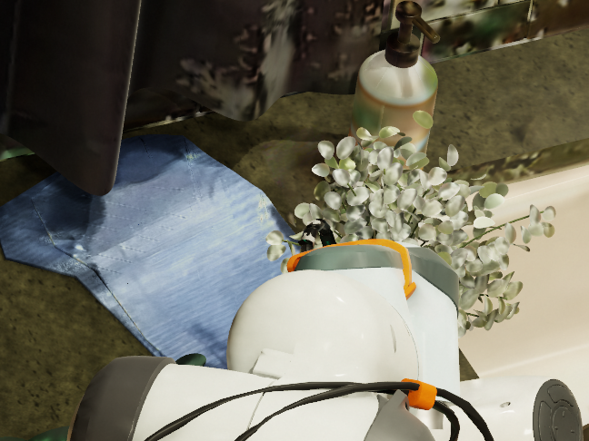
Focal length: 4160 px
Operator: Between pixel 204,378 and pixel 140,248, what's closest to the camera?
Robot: pixel 204,378
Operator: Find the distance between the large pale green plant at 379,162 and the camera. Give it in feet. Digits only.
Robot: 9.8
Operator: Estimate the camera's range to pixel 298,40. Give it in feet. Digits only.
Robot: 10.7
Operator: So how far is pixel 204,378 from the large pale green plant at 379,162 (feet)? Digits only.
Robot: 2.1
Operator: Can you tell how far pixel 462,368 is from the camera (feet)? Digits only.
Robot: 10.4
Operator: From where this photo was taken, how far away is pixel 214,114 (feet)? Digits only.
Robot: 11.0
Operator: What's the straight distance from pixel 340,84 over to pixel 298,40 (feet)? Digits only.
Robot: 0.2
